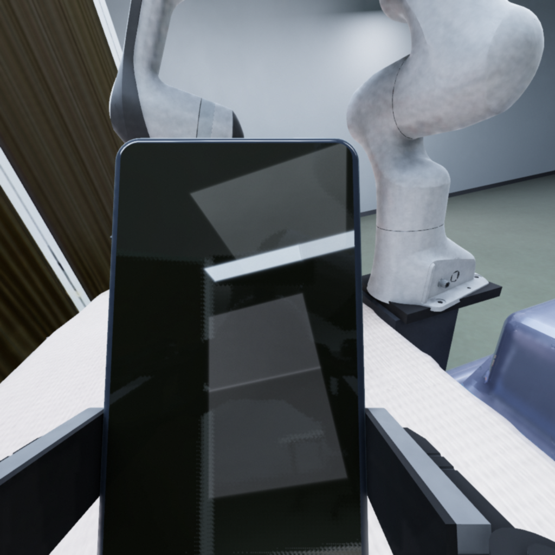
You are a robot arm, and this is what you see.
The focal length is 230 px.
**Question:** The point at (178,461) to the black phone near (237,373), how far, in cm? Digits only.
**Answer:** 2.8

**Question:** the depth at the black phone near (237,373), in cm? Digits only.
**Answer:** 6.4

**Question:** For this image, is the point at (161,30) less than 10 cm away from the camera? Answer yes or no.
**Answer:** No.

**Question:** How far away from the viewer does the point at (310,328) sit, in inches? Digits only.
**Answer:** 2.5

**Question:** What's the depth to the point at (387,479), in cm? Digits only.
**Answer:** 5.1

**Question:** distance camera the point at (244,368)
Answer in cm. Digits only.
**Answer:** 6.4

